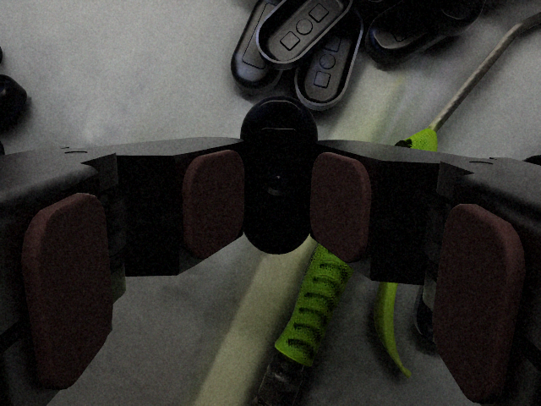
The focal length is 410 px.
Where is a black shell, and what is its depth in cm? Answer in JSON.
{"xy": [390, 41], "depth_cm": 21.4}
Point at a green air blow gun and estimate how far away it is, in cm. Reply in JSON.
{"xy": [316, 284], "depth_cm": 19.9}
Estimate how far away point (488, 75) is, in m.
0.222
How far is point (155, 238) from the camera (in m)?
0.109
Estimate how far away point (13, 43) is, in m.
0.243
